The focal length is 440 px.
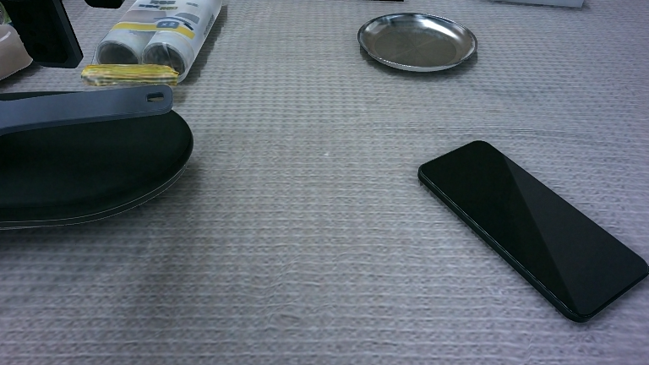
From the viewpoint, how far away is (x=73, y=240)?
1.029ft

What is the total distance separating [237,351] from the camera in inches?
9.99

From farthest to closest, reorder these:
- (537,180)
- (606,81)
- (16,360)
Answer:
(606,81), (537,180), (16,360)

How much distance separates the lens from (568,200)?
0.34m

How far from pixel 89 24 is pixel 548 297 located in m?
0.60

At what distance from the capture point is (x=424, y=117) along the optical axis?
417mm

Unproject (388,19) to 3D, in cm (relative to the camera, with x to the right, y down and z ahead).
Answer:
(8.0, -20.6, 55.1)

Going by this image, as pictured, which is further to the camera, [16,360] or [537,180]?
[537,180]

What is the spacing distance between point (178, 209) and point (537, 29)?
49.0 centimetres

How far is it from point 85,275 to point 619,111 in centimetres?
48.4

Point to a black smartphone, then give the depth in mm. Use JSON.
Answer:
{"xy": [554, 237], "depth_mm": 302}

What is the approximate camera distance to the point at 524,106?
433mm

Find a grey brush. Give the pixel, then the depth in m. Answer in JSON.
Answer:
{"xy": [69, 105], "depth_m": 0.283}

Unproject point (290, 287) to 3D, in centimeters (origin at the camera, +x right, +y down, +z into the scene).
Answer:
(-2.2, 6.8, 28.4)

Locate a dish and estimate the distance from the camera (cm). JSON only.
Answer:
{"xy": [405, 50], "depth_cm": 51.1}

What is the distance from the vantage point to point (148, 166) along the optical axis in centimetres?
31.2

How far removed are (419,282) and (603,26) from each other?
0.48 metres

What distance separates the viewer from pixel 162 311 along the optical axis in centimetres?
27.2

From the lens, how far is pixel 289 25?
22.18 inches

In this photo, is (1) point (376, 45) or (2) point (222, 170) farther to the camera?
(1) point (376, 45)
